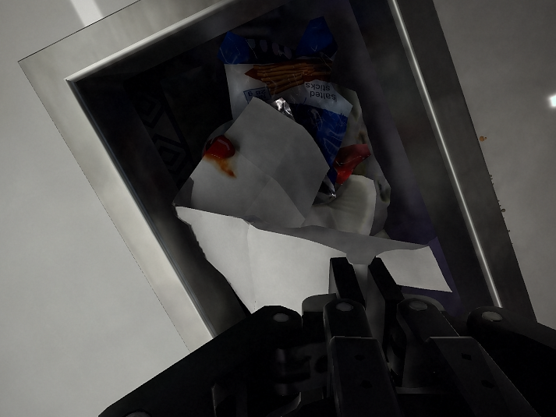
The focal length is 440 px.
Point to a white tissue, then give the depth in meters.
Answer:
(283, 174), 0.330 meters

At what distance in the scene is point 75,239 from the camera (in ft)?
0.768

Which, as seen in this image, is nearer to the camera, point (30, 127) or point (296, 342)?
point (296, 342)

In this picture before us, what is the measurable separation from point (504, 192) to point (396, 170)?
0.299 metres

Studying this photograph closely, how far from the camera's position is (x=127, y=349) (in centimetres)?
25.2

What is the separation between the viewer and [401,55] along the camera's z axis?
22.3cm

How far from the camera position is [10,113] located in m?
0.216

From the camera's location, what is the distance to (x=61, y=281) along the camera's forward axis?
240mm

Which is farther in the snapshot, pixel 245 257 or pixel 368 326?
pixel 245 257

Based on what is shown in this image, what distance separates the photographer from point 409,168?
528mm

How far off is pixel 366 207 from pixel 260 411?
1.006 ft

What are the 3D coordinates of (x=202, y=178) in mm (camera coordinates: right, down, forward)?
(-49, -19, 288)

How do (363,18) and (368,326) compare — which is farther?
(363,18)

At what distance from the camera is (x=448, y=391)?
0.299 ft

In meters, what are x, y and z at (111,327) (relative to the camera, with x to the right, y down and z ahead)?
(-0.094, 0.067, 0.248)

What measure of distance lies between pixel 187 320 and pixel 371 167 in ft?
0.867

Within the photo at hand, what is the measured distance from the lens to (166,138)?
448mm

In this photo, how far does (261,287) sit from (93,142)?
0.361 feet
